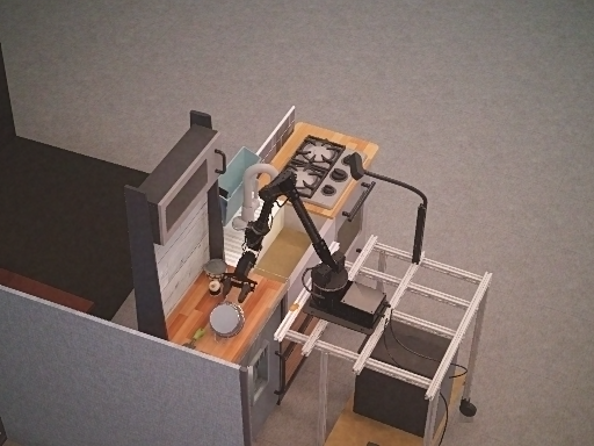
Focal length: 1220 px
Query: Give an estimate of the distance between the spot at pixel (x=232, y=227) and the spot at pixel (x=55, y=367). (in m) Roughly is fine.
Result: About 0.7 m
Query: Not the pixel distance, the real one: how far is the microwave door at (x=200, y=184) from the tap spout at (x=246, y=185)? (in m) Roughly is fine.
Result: About 0.4 m
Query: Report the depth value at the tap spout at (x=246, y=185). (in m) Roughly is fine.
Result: About 3.5 m
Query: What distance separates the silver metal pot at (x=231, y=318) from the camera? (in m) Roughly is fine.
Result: About 3.2 m
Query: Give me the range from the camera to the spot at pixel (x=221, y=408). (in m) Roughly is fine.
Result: About 3.1 m
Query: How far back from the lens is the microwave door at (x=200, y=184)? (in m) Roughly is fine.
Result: About 3.1 m
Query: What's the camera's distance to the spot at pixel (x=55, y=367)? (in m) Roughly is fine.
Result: About 3.3 m
